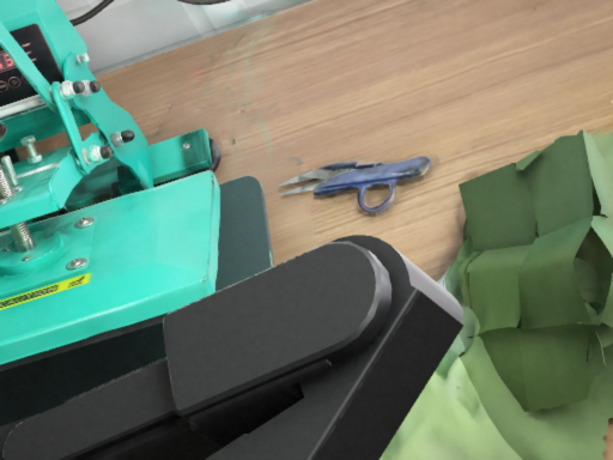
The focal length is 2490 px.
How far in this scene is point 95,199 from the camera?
90.21 inches

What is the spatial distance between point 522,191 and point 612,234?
109 millimetres

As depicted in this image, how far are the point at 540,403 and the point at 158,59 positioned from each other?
59.4cm

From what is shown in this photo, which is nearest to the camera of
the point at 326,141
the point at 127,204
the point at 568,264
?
the point at 568,264

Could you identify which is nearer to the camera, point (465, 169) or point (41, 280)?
point (41, 280)

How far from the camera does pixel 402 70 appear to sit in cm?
227.1

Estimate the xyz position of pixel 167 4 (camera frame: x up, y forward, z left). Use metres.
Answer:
(0.215, 2.370, 0.133)

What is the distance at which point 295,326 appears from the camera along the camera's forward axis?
5.361 feet

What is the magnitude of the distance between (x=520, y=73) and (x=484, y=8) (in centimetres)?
8.7

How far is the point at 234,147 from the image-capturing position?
2289 millimetres

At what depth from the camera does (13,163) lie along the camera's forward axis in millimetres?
2180

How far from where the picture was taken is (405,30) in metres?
2.295

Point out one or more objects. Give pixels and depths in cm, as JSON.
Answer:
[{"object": "blue thread snips", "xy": [359, 180], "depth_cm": 220.8}, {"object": "dark power cord", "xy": [80, 18], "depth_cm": 224.5}]

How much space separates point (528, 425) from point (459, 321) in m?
0.336

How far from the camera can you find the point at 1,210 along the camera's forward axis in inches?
79.53

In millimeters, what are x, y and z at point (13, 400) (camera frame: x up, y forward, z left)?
(-148, 2154, 253)

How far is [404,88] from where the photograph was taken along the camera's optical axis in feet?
7.414

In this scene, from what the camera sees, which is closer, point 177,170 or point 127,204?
point 127,204
